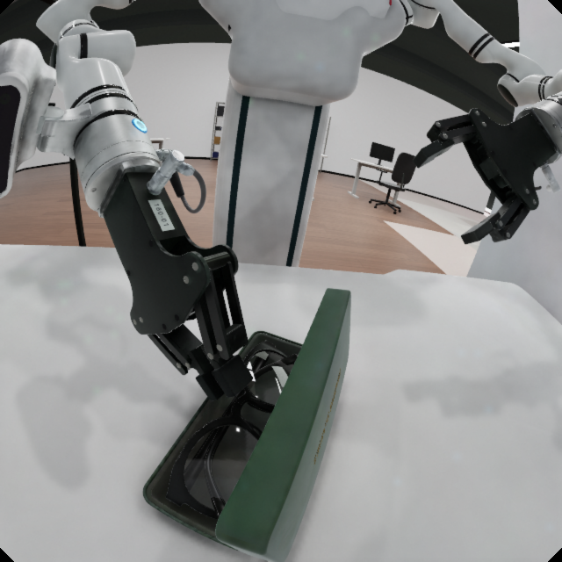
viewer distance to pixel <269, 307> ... 282 millimetres
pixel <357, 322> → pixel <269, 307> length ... 98 millimetres
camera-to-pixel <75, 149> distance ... 126 millimetres
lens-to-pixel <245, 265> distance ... 354 millimetres
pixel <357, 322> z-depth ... 280 millimetres
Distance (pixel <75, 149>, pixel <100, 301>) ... 169 millimetres
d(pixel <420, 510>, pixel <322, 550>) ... 69 millimetres
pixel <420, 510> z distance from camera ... 110 millimetres
